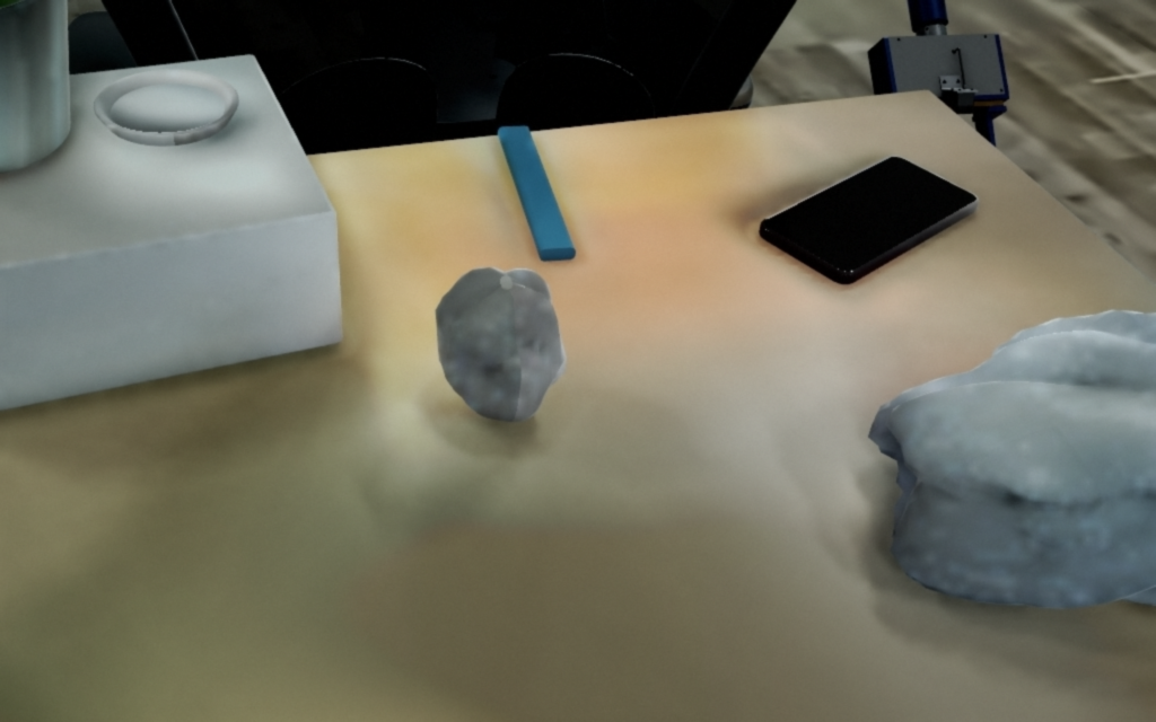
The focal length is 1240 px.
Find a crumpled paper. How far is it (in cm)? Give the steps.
Position in the image: (488, 348)
Endpoints: (481, 267), (517, 421)
Span in the image = sqrt((517 - 481)**2 + (421 - 267)**2) = 158 px
Physical span ~ 8.0 cm
Distance from the camera = focal length * physical span / span in the image = 1240 * 8.0 / 158 = 62.8 cm
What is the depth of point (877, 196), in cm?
81.9
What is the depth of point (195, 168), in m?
0.64
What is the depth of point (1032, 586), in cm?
54.2
